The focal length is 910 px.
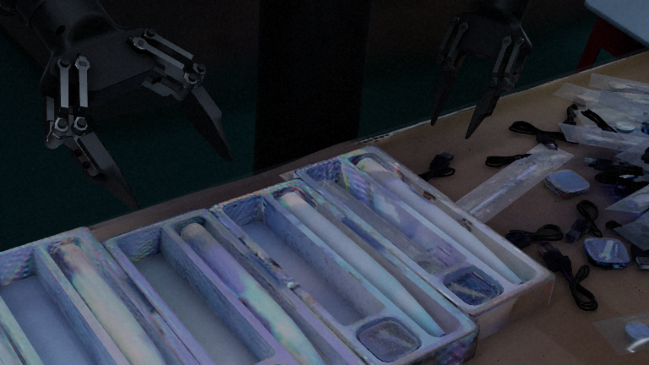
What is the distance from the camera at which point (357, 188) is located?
0.940 meters

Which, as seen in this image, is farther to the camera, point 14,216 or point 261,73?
point 14,216

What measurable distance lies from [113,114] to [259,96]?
1541 mm

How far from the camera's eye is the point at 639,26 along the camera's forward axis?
2.042 meters

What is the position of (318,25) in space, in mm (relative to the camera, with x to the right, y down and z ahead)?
(-7, -171, 996)

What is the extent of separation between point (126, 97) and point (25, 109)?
286mm

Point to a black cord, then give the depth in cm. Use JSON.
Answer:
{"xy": [437, 163], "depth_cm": 100.3}

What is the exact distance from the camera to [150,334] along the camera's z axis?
72.9cm

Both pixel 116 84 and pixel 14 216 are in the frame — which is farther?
pixel 14 216

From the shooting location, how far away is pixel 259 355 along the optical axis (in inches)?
28.84

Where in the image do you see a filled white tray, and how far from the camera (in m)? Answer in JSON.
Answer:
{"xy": [391, 200], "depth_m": 0.897}

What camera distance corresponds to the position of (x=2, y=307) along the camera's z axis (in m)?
0.729

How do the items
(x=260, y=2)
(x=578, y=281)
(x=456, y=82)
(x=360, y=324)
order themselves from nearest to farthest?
(x=360, y=324) → (x=578, y=281) → (x=260, y=2) → (x=456, y=82)

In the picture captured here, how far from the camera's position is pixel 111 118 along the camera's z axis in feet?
8.274

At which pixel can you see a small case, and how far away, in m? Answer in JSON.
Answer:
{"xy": [608, 257], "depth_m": 0.880}

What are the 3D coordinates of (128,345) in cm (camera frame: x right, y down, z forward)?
(-15.1, 12.6, 70.5)

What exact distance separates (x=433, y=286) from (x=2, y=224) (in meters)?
1.606

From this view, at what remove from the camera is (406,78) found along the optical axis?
2946 millimetres

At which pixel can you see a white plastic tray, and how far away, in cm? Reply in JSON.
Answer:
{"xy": [330, 286], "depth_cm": 82.5}

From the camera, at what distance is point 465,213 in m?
0.886

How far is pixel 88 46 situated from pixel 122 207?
1640 millimetres
